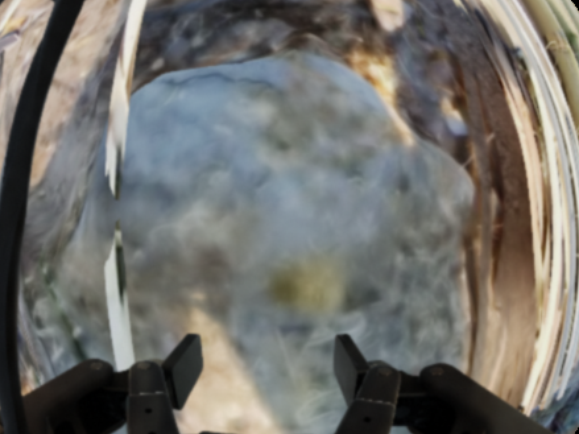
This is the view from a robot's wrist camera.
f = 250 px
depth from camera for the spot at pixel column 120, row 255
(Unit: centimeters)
around 19.8 cm
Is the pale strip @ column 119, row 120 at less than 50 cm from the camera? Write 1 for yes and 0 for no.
1
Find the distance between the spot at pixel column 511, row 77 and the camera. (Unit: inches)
around 9.5 in
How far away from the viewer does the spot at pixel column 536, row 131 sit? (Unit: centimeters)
around 23.7 cm
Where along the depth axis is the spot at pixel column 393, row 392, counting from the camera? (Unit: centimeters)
around 5.8 cm
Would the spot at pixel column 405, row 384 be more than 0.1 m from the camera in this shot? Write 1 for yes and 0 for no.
0
